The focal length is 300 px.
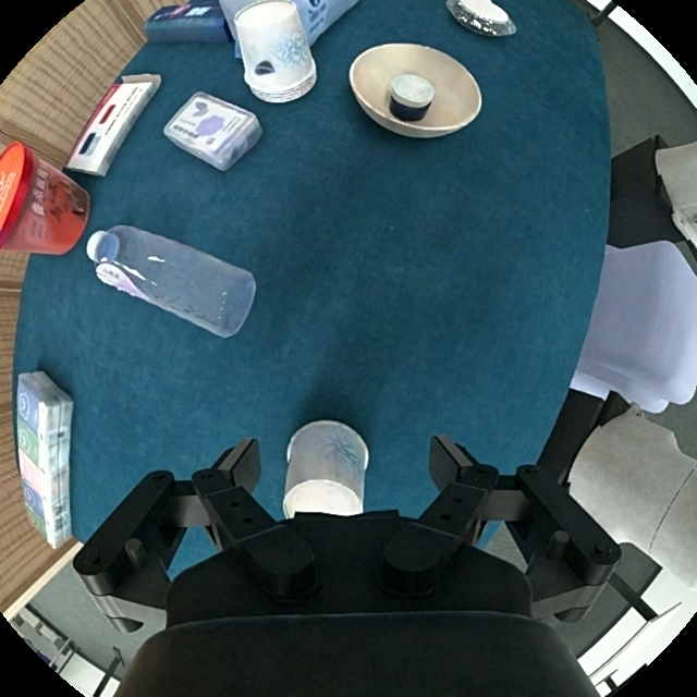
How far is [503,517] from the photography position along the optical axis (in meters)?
0.089

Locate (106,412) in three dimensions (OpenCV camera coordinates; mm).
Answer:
(-272, 71, 256)

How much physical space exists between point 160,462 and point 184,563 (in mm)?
155

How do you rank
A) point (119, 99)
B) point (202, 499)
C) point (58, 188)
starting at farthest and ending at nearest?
point (119, 99) → point (58, 188) → point (202, 499)

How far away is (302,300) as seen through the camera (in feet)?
0.824

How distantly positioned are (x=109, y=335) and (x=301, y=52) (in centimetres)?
33.8

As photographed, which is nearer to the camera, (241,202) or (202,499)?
(202,499)

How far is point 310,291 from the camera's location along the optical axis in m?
0.251

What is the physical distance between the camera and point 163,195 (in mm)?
237

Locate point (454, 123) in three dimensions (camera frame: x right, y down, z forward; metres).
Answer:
(0.098, -0.208, 0.212)

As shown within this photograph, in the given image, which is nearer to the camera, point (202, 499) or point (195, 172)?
point (202, 499)

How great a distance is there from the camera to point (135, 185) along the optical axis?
23.4 cm

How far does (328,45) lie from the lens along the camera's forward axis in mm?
223

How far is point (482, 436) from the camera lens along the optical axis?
0.267m

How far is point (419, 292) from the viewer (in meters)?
0.253

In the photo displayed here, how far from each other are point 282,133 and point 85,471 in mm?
462

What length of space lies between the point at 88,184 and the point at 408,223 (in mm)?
381
